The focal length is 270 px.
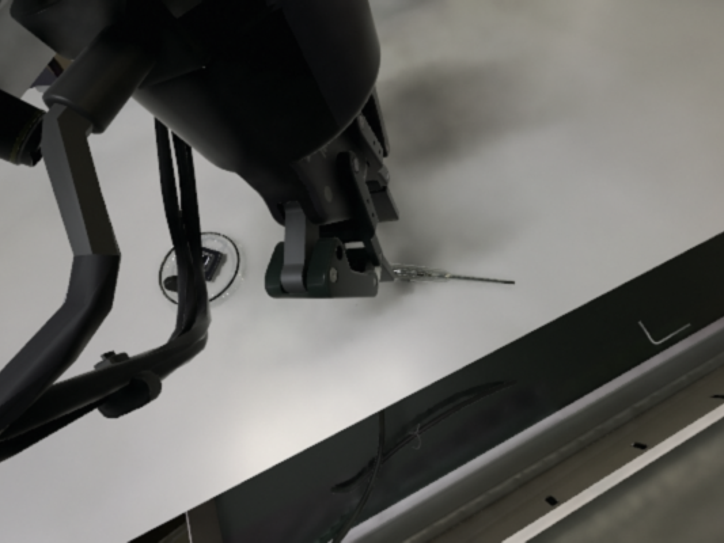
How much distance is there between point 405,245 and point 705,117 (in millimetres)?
412

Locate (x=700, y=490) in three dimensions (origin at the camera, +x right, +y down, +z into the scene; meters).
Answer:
(0.252, 0.162, 0.177)

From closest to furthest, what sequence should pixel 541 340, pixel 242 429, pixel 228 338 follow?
pixel 242 429 → pixel 228 338 → pixel 541 340

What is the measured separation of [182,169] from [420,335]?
0.704 feet

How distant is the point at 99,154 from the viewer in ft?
1.206

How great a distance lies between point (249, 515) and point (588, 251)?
1.546 feet

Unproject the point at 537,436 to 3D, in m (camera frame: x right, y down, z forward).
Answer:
(0.220, 0.204, 0.313)

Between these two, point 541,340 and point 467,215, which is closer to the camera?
point 467,215

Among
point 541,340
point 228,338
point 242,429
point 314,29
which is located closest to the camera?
point 314,29

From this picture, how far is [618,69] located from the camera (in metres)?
0.334

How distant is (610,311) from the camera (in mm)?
343

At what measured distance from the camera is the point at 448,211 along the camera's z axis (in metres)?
0.286

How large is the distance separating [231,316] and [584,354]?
0.431 m

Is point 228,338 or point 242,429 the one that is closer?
point 242,429

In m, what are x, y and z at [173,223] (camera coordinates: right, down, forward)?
(-0.102, -0.027, 0.155)

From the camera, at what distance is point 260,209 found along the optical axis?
0.312 m

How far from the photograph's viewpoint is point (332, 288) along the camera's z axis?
9.8 cm

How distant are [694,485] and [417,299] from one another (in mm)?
250

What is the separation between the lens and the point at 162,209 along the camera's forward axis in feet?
1.069

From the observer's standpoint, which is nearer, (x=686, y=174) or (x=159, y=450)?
(x=159, y=450)

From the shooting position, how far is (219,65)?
5.9cm

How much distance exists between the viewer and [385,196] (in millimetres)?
185

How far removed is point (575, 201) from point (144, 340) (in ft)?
1.518
